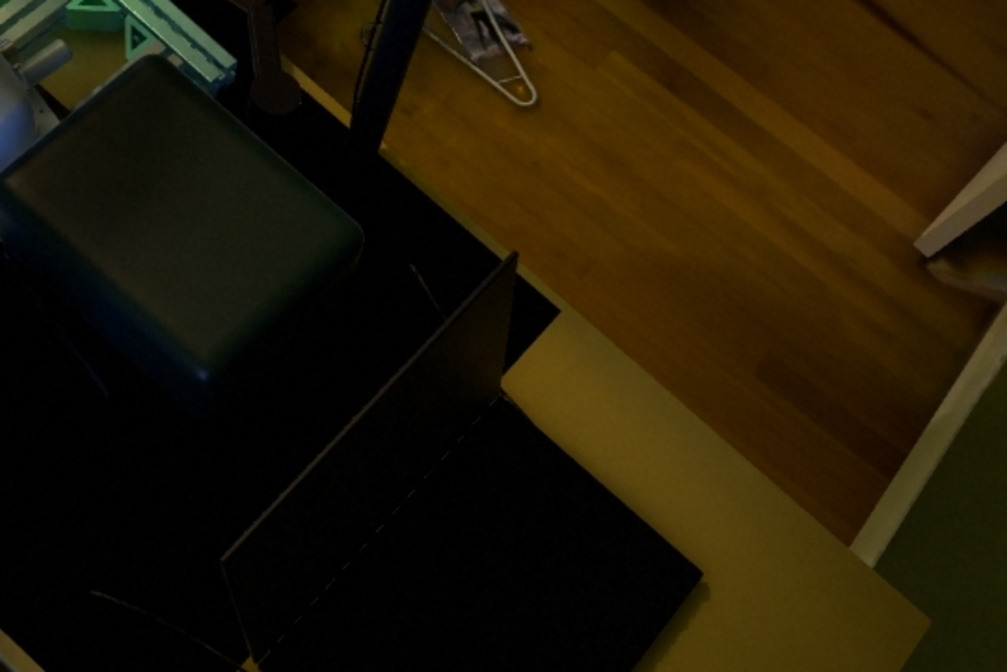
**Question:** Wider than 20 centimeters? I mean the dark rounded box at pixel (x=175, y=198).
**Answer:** Yes

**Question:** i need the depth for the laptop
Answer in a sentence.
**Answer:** Its depth is about 110.6 centimeters.

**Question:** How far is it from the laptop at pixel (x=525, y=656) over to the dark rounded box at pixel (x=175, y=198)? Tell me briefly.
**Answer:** Approximately 50.2 centimeters.

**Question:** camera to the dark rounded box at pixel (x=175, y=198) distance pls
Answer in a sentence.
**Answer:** The depth is 108.3 centimeters.

